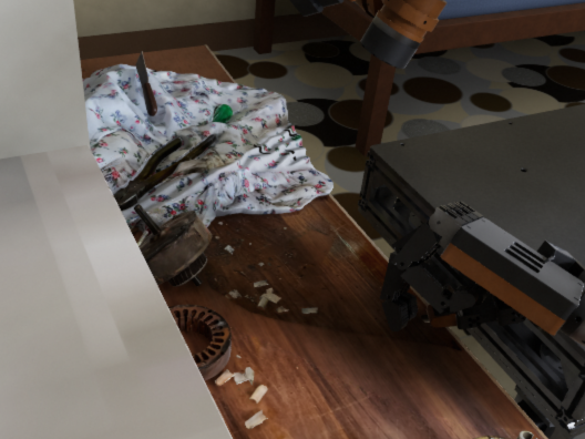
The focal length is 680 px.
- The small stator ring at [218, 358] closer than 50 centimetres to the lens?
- no
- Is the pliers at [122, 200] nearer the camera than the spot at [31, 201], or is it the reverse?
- That's the spot at [31, 201].
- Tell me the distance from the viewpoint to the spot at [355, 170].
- Roughly 186.9 centimetres.
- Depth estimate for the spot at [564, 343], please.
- Estimated at 84.8 centimetres.
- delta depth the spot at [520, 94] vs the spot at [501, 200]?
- Close to 127.7 centimetres.
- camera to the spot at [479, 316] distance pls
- Roughly 73.3 centimetres.
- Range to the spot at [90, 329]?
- I'd estimate 42.2 centimetres.
